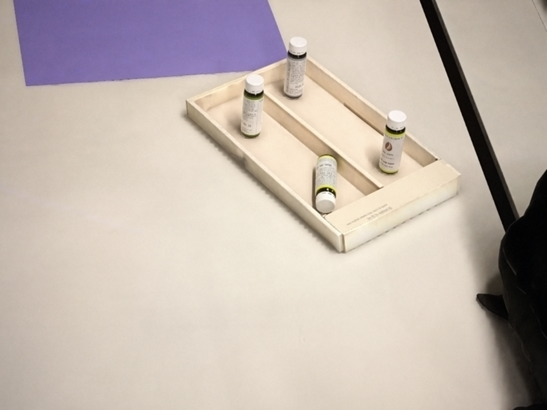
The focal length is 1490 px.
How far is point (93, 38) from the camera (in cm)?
188.2
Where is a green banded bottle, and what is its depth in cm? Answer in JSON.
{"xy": [247, 126], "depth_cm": 173.8}
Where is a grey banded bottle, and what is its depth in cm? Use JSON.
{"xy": [294, 79], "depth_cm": 179.2}
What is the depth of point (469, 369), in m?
1.498
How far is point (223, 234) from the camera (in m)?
1.625
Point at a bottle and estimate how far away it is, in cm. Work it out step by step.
Position in the image: (324, 181)
Edges: (315, 176), (336, 176)
Size in the image = 336 - 315 = 21 px
True size: about 2.4 cm
Distance = focal length * true size / size in the image = 1490 * 2.4 / 21 = 170.3 cm
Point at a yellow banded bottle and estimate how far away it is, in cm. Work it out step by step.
Position in the image: (391, 145)
Edges: (381, 148), (402, 151)
Size in the image = sqrt((402 - 381)^2 + (151 - 148)^2) = 21 px
True size: about 2.3 cm
Distance = focal length * true size / size in the image = 1490 * 2.3 / 21 = 163.2 cm
